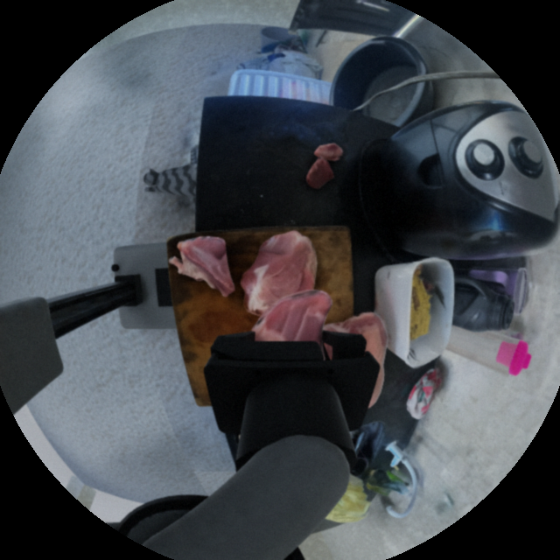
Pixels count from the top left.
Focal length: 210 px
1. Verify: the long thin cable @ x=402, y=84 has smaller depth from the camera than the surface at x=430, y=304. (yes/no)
yes
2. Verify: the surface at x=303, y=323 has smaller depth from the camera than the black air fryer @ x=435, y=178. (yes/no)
yes
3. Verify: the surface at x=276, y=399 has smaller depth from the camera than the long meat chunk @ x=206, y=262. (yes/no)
yes
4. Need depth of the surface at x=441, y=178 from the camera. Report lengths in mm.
Approximately 206mm.
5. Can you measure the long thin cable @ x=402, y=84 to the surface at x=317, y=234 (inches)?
roughly 11.1in
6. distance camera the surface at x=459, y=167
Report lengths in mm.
It's about 174mm away.
